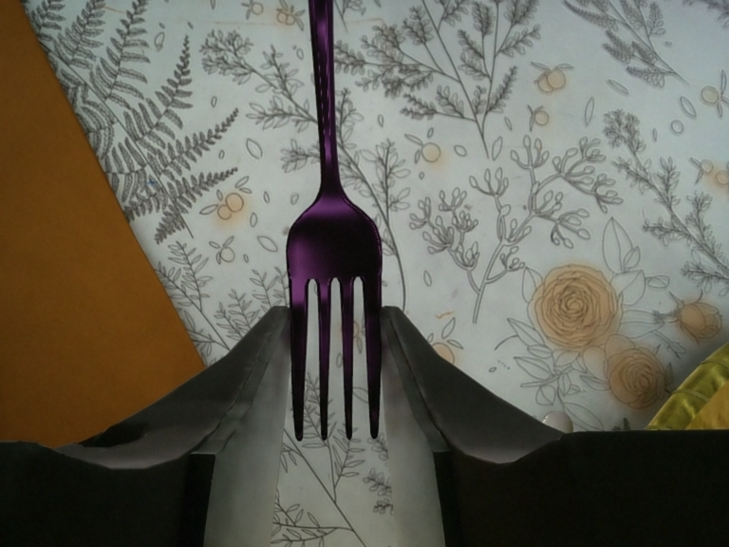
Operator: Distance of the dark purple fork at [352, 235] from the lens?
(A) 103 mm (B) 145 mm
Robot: (B) 145 mm
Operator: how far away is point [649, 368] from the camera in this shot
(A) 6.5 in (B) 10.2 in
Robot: (B) 10.2 in
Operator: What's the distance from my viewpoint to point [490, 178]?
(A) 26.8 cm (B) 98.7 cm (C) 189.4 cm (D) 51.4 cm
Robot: (A) 26.8 cm
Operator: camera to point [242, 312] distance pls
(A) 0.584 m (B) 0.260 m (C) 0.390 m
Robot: (B) 0.260 m
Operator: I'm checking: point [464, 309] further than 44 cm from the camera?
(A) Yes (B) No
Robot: (B) No
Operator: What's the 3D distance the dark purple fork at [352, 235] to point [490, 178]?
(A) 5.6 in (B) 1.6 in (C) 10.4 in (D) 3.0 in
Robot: (A) 5.6 in
